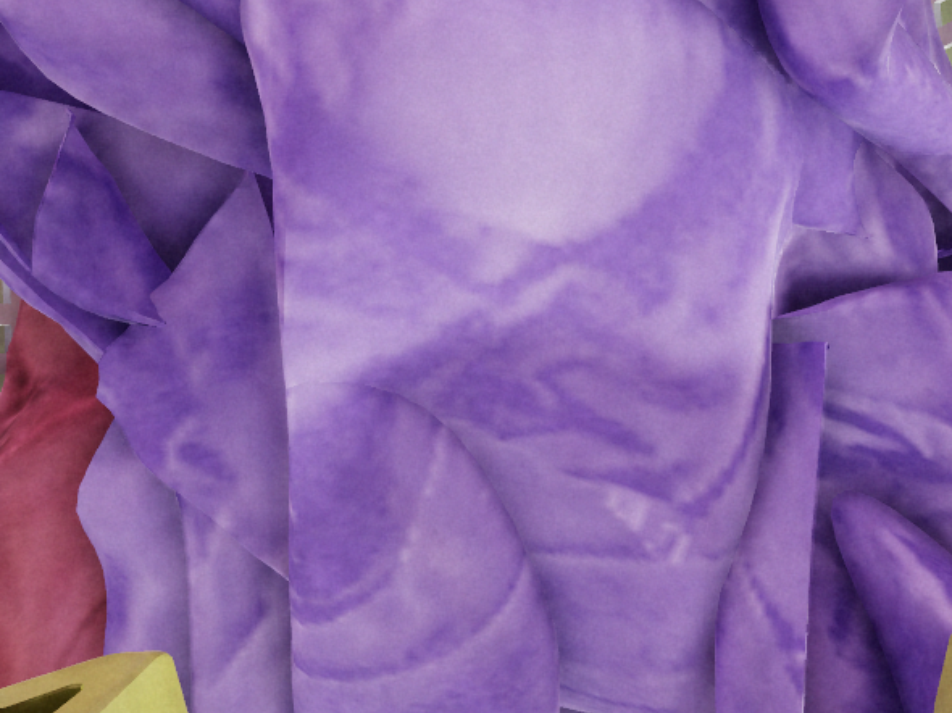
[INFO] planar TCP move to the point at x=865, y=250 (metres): right: 0.05 and up: 0.02
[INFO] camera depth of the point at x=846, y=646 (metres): 0.15
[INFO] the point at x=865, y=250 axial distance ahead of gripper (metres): 0.07
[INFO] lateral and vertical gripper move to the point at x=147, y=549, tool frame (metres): left: 0.07 and down: 0.03
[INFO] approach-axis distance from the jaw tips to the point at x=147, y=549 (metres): 0.05
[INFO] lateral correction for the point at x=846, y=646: right
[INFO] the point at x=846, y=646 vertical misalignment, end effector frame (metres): down: 0.04
